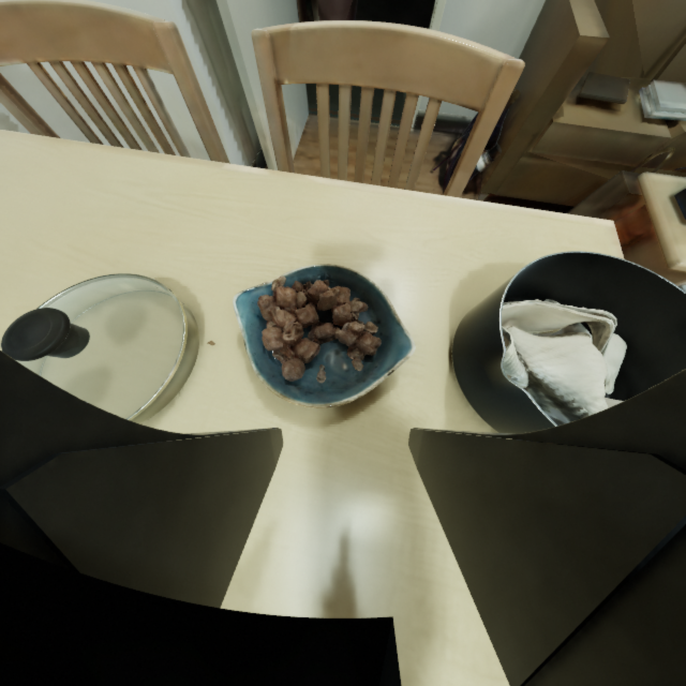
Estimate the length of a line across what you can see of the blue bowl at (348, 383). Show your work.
Real span ≈ 18.3 cm
Edges: (250, 365), (393, 306)
Span in pixels = sqrt((393 - 250)^2 + (365 - 306)^2) = 155 px
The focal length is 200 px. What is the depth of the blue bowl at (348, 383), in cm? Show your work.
Depth = focal length * real span / span in pixels = 200 * 18.3 / 155 = 23.6 cm
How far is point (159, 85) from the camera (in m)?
0.783
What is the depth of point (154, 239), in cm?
32.6
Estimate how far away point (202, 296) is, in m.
0.293
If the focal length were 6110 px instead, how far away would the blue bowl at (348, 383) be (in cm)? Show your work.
Depth = focal length * real span / span in pixels = 6110 * 18.3 / 155 = 721.4 cm
